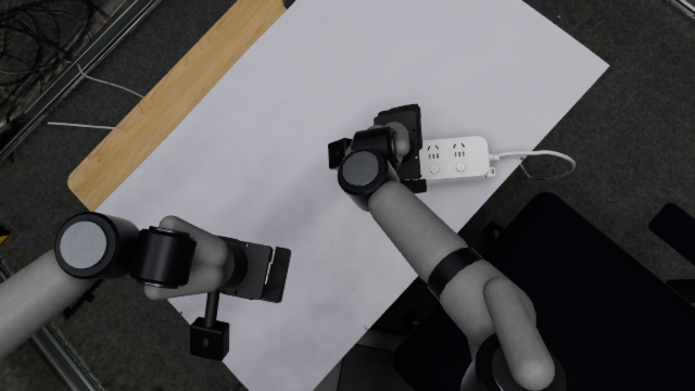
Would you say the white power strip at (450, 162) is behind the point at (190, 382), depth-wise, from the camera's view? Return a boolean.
False
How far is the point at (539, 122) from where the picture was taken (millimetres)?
It's roughly 873 mm from the lens.
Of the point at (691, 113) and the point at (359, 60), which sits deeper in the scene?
The point at (691, 113) is the farther one.
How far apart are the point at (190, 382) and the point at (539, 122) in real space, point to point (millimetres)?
That's roughly 1241 mm.
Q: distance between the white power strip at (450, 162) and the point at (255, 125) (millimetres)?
Just about 350 mm.
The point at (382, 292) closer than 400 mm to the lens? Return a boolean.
False
